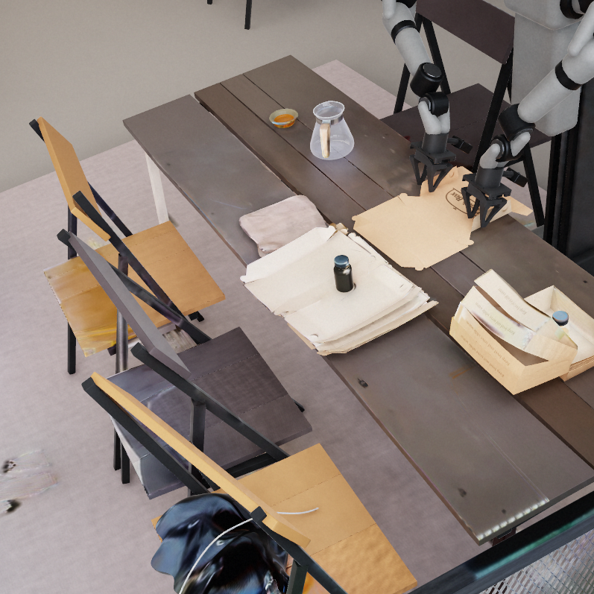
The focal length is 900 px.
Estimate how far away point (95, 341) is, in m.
2.397
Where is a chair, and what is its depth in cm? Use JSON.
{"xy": [178, 290], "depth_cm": 250.4}
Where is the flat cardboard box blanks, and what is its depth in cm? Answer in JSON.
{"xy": [329, 317], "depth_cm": 193.2}
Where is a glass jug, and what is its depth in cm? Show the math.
Pixel: (333, 134)
Edge pixels: (332, 100), (332, 160)
Span in pixels = 160 - 100 = 60 px
Real span ≈ 15.5 cm
Distance from the camera = focal length * real span / span in pixels = 900 * 15.5 / 60 = 232.5 cm
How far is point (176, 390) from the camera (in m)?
2.233
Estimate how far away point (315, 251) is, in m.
2.098
